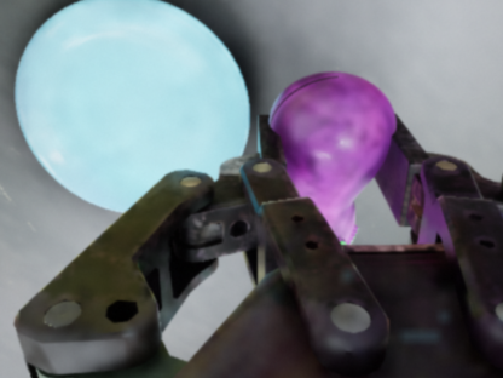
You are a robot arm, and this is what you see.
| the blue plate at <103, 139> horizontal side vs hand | left |
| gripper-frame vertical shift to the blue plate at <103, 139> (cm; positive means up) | -2.0 |
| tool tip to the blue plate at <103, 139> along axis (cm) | 4.2 |
